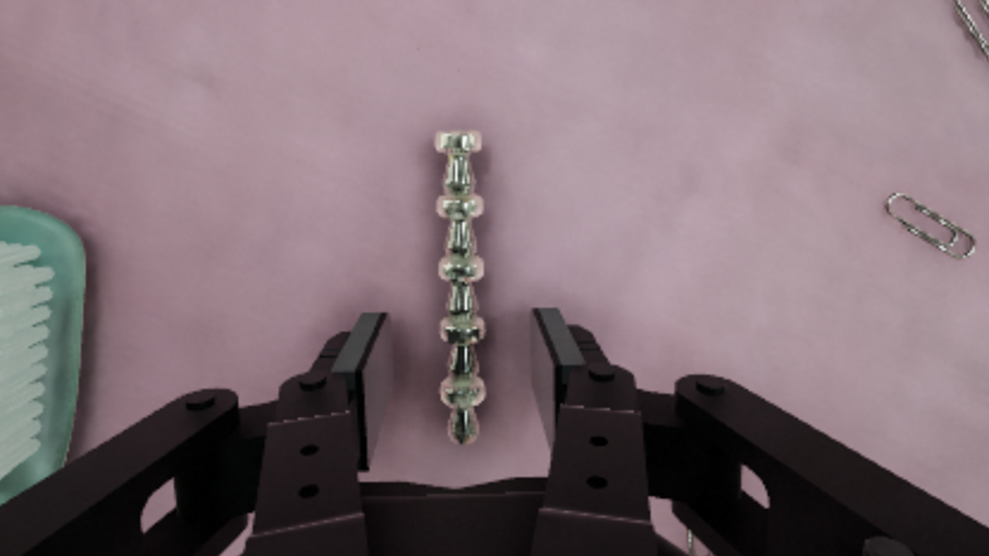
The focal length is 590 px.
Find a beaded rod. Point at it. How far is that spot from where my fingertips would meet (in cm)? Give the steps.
Where the fingertips would meet: pixel (460, 355), depth ≈ 15.0 cm
Beaded rod: pixel (458, 266), depth ≈ 14.6 cm
Forward = object depth − fingertip depth = 14.6 − 15.0 = -0.4 cm
Right of the fingertips ≈ 0.0 cm
Down from the fingertips ≈ -2.3 cm
Distance = √(forward² + right² + down²) = √((-0.4)² + 0.0² + (-2.3)²) = 2.3 cm
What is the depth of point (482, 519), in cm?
7.5
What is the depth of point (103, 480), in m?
0.082
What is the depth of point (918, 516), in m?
0.072
